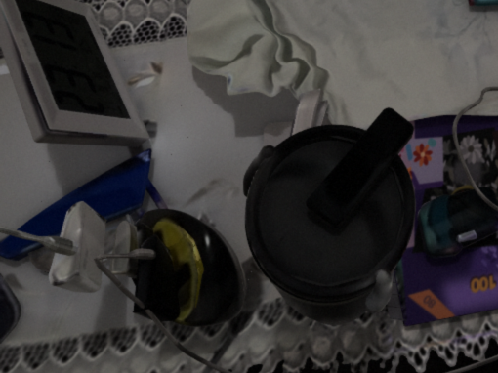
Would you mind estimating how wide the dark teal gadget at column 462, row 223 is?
6.4 centimeters wide.
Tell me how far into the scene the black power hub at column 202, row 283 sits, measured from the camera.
I'd say 49.8 centimeters.
